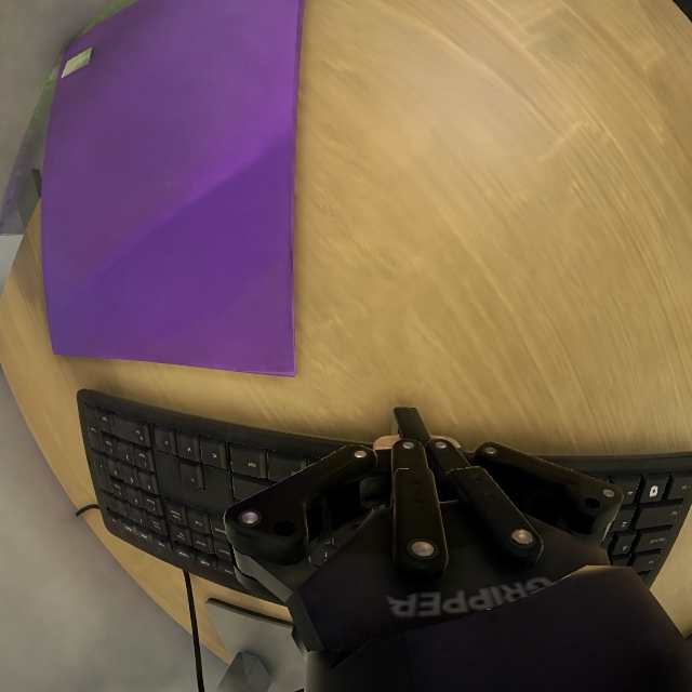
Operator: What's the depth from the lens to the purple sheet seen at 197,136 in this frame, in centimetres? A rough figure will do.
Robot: 16 cm.
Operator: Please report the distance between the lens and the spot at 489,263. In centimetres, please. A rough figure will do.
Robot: 15 cm.
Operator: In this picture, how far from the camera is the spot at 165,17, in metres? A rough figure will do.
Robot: 0.14 m.
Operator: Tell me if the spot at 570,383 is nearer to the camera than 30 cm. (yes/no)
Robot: Yes.
